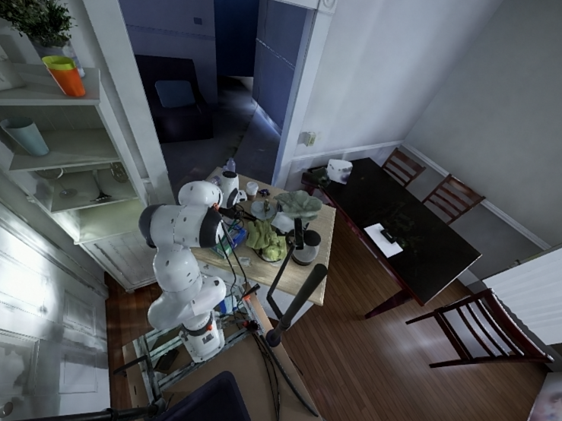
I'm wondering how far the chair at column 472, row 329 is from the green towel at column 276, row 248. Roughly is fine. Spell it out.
Five feet.
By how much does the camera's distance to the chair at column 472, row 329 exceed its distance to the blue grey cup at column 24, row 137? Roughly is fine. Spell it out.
Two feet.
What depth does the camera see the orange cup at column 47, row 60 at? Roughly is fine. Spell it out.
Two feet.
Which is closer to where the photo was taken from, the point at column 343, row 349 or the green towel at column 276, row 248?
The green towel at column 276, row 248.
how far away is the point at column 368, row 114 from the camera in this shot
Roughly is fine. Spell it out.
Seven feet.
